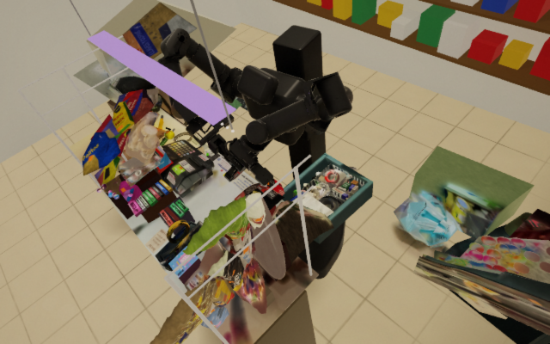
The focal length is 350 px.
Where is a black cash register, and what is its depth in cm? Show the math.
Location: (189, 164)
Endpoints: (165, 182), (198, 149)
Size in pixels = sqrt((198 - 165)^2 + (182 - 149)^2) = 47 px
True size: about 22.2 cm
Distance from the camera = focal length * true size / size in pixels = 350 * 22.2 / 47 = 165.3 cm
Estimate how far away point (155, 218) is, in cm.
154.5
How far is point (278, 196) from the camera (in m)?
1.385
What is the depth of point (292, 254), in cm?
131.6
